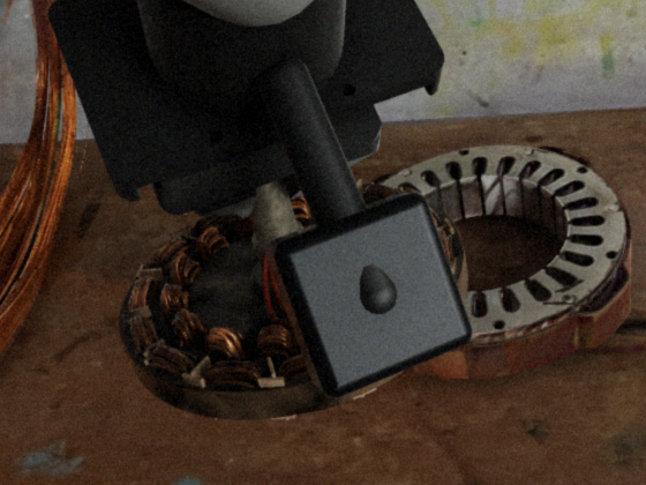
**What's the length of the vector from the grey stator core ring at (599, 241) to the surface at (227, 154)?
1: 83.0 centimeters
2: 44.8 centimeters
3: 24.2 centimeters**
3

**Which has more distance from the camera: the grey stator core ring at (599, 241) or the surface at (423, 231)?
1: the grey stator core ring at (599, 241)
2: the surface at (423, 231)**
1

**Which is closer to where the photo was taken from, the surface at (384, 96) or the surface at (481, 359)?
1: the surface at (384, 96)
2: the surface at (481, 359)**
1

**Tell me the distance from the viewpoint to the surface at (187, 377).
1: 274.4 centimeters
2: 68.8 centimeters
3: 137.4 centimeters
4: 34.4 centimeters**
4

